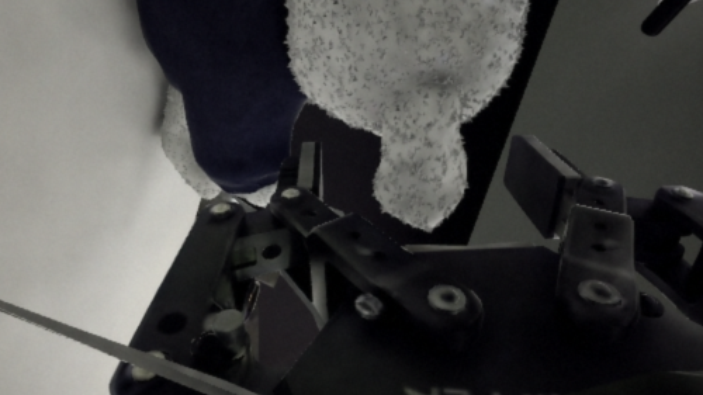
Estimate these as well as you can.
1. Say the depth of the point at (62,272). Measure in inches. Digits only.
10.2
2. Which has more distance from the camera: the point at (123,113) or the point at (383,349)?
point at (123,113)
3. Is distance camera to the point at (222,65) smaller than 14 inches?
yes
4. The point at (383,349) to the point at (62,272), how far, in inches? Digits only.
10.3
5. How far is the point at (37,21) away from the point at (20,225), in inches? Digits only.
3.9
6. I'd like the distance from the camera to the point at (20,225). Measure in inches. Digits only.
7.8
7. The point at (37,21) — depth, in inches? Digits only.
6.3
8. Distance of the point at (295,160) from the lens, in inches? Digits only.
5.9
